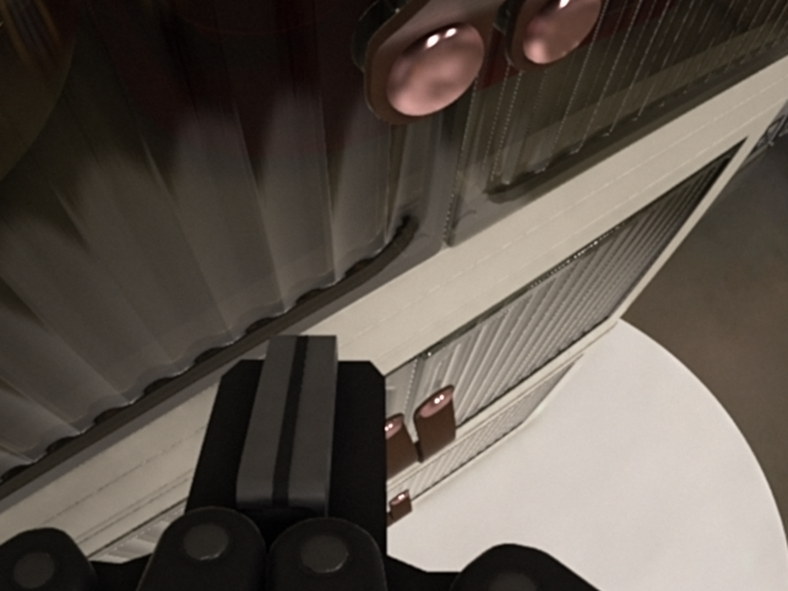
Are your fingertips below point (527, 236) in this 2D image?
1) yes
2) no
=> 1
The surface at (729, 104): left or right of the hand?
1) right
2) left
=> 1
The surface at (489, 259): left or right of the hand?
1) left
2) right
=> 2
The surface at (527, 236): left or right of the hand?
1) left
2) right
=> 2
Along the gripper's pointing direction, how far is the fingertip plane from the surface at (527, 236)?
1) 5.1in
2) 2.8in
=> 2
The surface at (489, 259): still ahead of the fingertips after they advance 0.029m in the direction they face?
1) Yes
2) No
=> 1
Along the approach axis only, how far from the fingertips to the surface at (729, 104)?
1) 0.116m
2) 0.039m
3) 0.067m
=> 1
